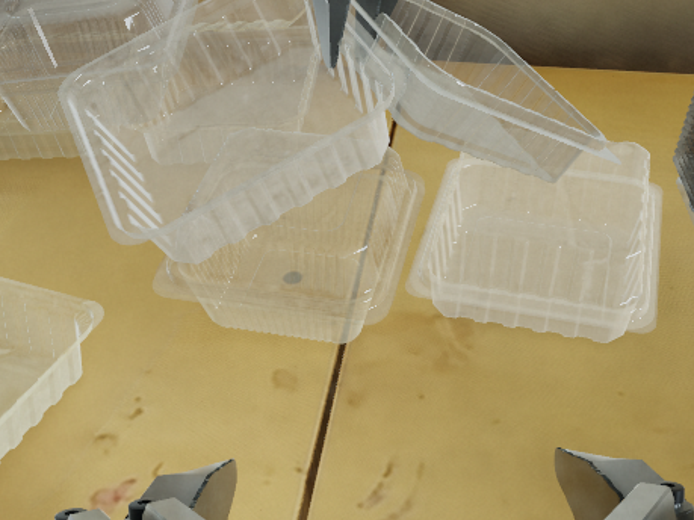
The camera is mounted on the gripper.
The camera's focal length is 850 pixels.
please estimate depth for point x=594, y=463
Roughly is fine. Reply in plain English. 0.19 m, roughly.
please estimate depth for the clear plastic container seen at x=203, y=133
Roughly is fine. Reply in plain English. 0.33 m, roughly.
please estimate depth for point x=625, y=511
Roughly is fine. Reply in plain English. 0.14 m, roughly.
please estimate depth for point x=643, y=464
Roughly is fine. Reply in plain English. 0.19 m, roughly.
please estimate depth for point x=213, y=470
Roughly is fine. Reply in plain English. 0.20 m, roughly.
